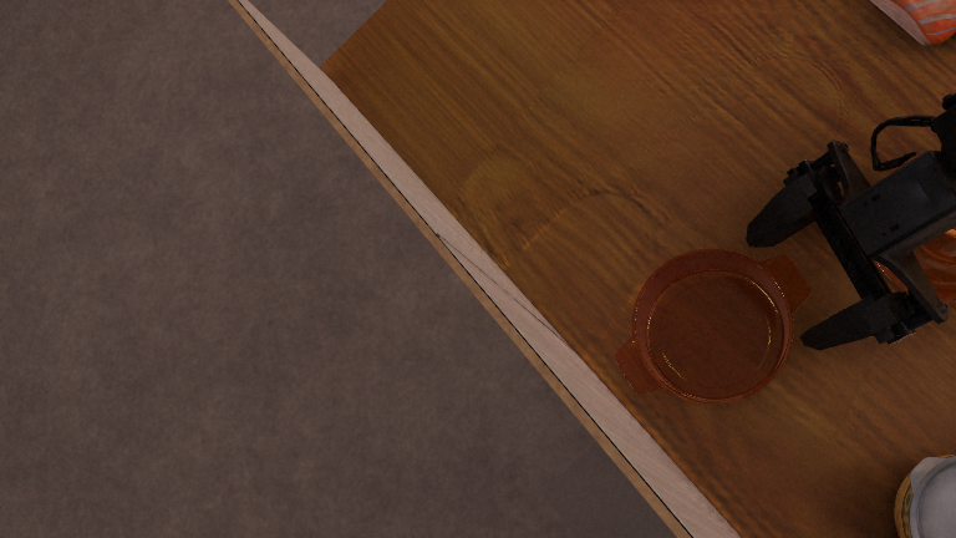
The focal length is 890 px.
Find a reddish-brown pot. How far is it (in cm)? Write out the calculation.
Position in the image: (711, 338)
Edges: (632, 313), (792, 336)
Size in pixels = √((792 - 632)² + (336 - 313)²) = 162 px
Real size ≈ 8.5 cm
Distance from the camera = focal length × real size / size in pixels = 890 × 8.5 / 162 = 46.7 cm
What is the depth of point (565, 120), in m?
0.57
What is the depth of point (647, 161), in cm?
55.1
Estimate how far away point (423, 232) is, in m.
0.41
